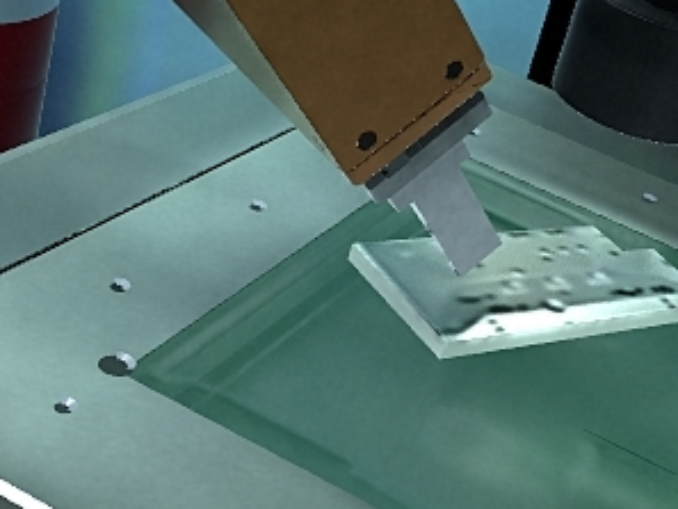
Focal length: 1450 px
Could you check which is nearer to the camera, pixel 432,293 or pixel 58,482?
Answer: pixel 58,482
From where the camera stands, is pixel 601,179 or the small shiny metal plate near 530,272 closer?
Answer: the small shiny metal plate near 530,272
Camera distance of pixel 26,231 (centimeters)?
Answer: roughly 48.2 cm
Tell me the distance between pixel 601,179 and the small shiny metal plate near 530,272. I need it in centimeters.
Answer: roughly 12.0 cm
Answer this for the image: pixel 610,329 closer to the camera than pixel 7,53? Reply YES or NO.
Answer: YES
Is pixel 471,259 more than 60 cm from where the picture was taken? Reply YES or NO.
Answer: NO
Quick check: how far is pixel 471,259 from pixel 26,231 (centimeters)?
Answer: roughly 15.2 cm
